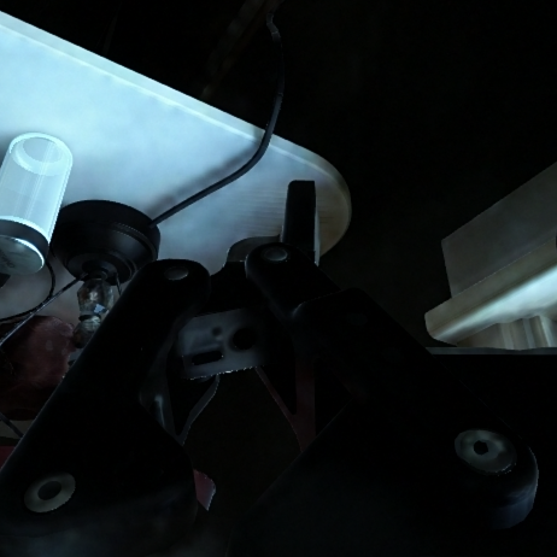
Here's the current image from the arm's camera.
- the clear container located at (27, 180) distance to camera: 39 cm.
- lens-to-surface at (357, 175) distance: 63 cm.
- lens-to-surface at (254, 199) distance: 48 cm.
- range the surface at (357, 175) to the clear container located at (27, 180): 34 cm.
